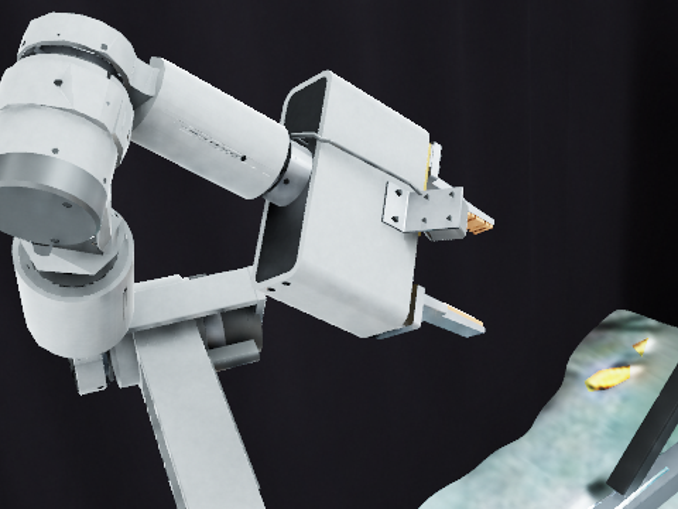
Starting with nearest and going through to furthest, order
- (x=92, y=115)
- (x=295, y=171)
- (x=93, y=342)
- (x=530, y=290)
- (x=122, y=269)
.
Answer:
(x=92, y=115) < (x=295, y=171) < (x=122, y=269) < (x=93, y=342) < (x=530, y=290)

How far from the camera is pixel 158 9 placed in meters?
1.266

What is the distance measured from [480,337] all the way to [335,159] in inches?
55.68

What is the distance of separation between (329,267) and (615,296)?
198.6cm

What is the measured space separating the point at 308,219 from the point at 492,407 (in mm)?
1584

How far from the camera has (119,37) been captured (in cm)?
56.7

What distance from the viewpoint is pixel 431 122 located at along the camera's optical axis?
1699 millimetres

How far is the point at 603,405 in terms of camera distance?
2338 millimetres

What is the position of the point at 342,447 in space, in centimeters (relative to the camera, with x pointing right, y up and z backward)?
(0.6, -32.0, -186.7)

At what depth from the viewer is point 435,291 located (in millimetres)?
1883

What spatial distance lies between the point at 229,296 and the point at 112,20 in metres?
0.557

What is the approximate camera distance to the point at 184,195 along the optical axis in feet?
4.593

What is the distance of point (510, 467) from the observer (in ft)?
7.297

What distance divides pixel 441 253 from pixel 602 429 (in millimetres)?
677

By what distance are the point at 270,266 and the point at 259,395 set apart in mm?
1009

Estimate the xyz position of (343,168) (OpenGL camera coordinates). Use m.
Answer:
(0.003, 0.050, -0.653)

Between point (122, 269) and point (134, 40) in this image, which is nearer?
point (122, 269)

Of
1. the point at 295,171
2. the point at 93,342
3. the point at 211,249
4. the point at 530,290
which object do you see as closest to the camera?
the point at 295,171

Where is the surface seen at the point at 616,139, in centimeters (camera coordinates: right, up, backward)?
(56.3, 23.4, -226.4)

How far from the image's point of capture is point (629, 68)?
7.203ft

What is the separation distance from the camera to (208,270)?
1.470 meters

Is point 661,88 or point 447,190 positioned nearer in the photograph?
point 447,190

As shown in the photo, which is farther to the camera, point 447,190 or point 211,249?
point 211,249
